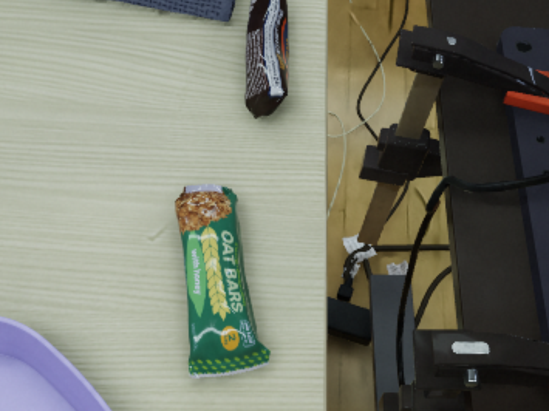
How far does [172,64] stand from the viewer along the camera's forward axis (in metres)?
0.61

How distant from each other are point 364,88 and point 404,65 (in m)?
1.06

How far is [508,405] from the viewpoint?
0.39 metres

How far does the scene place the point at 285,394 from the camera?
0.48 metres

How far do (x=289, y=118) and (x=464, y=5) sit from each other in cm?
15.3

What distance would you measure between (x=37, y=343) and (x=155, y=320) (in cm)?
7.1

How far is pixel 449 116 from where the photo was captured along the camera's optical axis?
480 millimetres

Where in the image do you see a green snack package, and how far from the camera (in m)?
[237, 346], 0.476 m

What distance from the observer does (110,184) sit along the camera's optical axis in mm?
551

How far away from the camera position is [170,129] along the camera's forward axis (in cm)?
57.6

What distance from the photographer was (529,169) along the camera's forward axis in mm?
446

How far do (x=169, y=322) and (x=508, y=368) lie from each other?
0.23m

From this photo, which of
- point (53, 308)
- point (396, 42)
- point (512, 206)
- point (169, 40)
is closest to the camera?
point (512, 206)

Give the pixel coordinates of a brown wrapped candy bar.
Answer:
[274,28]

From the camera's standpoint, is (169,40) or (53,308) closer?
(53,308)

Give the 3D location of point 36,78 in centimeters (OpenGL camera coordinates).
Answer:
(-17.3, 9.4, -59.5)

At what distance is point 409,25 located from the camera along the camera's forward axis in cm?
160.0

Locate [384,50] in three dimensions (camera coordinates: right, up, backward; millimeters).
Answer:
(225, 319, -1560)
